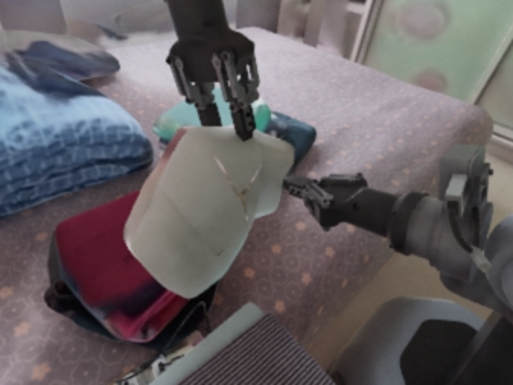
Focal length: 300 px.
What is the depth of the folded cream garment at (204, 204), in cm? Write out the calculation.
True size ≈ 17.5 cm
Edge pixels: (157, 281), (243, 141)
Size in pixels = sqrt((243 - 157)^2 + (281 - 141)^2) = 164 px
Depth = focal length * true size / size in pixels = 300 * 17.5 / 164 = 32.0 cm
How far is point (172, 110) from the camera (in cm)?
85.1
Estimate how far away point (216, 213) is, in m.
0.322
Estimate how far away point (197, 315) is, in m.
0.568
